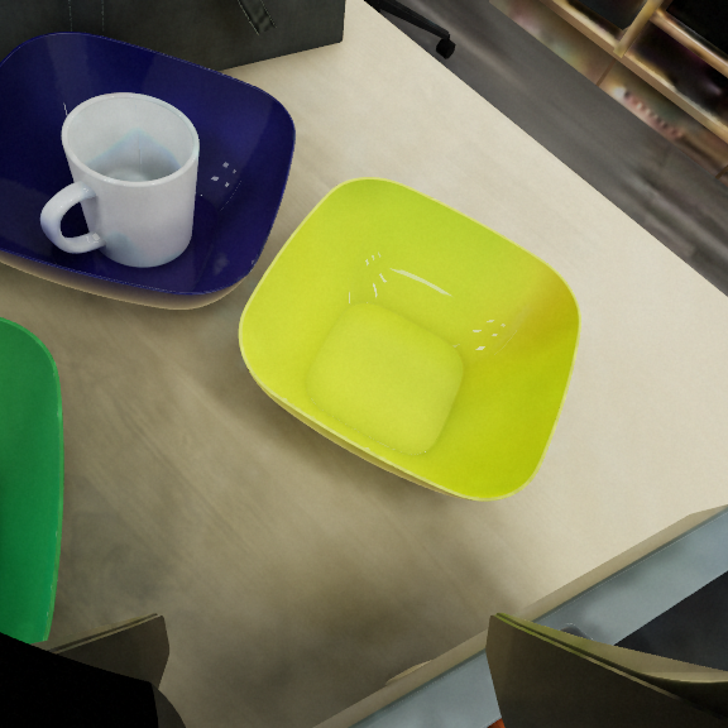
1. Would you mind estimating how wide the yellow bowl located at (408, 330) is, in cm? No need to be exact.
About 20 centimeters.
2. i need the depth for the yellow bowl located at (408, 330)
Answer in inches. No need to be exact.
That's 18 inches.
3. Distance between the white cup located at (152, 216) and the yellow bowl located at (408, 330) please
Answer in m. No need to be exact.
About 0.20 meters.
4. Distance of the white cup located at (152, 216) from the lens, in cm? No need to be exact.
Approximately 37 centimeters.
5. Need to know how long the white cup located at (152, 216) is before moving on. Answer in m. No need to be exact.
0.11 meters.
